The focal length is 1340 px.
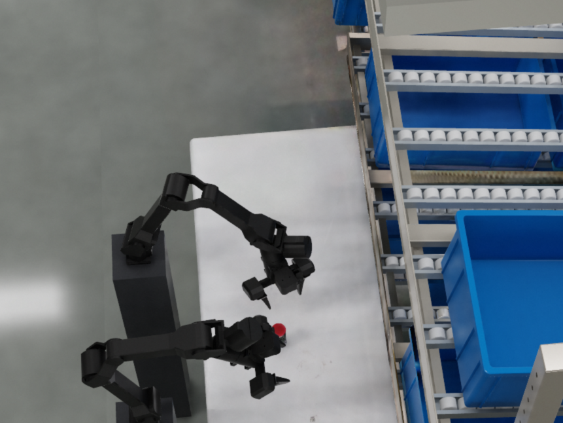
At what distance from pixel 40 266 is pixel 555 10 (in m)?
3.209

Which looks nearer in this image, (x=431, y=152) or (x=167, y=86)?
(x=431, y=152)

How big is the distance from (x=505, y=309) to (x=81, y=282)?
2.123 meters

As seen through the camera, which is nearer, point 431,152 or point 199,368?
point 431,152

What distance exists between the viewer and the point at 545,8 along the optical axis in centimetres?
164.6

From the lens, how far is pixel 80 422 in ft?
14.119

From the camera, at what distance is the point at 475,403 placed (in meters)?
2.646

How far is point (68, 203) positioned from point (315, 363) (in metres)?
1.544

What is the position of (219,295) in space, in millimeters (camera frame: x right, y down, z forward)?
(-169, 229, 3632)

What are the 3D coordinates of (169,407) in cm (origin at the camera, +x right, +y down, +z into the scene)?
(-27.7, 48.5, 330.6)

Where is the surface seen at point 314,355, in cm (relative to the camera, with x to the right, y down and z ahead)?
(8.7, 38.0, 353.4)

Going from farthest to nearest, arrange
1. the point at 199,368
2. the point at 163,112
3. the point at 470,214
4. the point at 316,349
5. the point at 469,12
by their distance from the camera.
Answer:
the point at 163,112, the point at 199,368, the point at 316,349, the point at 470,214, the point at 469,12

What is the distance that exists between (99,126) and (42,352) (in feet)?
3.025

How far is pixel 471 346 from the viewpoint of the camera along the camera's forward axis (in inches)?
103.22

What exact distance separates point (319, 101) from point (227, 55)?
1.343ft

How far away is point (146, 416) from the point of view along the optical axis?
3150 mm

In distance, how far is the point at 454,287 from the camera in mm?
2721

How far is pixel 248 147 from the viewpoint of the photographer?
3887 mm

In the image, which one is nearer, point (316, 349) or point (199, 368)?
point (316, 349)

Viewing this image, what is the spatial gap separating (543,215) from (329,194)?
45.57 inches

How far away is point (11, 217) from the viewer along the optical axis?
15.464 feet

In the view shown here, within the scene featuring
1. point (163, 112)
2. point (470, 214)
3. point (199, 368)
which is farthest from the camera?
point (163, 112)

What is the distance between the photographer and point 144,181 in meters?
4.785
